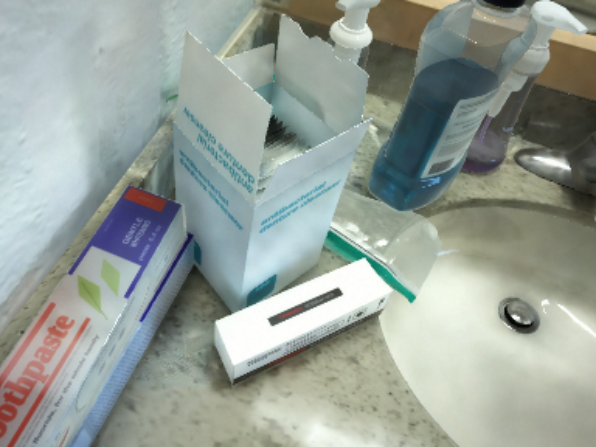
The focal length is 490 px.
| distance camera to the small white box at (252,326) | 399 mm |
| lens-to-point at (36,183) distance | 324 mm |
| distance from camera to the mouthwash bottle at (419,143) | 489 mm |
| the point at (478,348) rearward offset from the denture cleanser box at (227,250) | 226 mm |
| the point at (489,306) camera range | 675 mm |
